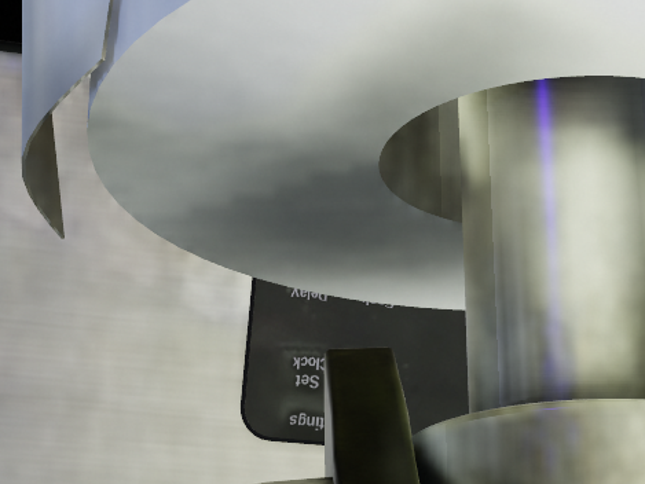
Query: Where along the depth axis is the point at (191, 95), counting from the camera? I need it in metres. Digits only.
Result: 0.146
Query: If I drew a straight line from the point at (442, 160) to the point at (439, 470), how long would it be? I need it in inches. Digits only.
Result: 2.0
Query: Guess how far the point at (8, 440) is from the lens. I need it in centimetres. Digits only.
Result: 48.6
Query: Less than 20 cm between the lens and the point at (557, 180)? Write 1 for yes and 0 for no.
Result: 1
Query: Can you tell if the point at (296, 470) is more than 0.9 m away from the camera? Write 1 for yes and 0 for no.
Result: 0
